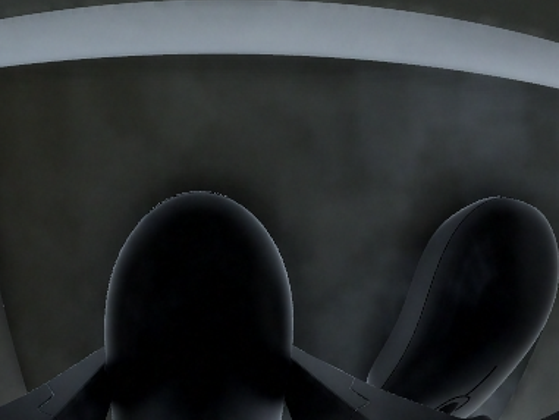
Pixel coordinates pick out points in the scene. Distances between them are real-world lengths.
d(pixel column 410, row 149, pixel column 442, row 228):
3.1 centimeters.
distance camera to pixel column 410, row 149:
13.2 centimeters.
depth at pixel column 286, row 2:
3.4 centimeters.
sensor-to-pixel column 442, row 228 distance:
13.8 centimeters.
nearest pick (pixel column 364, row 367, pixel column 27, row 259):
Pixel column 27, row 259.
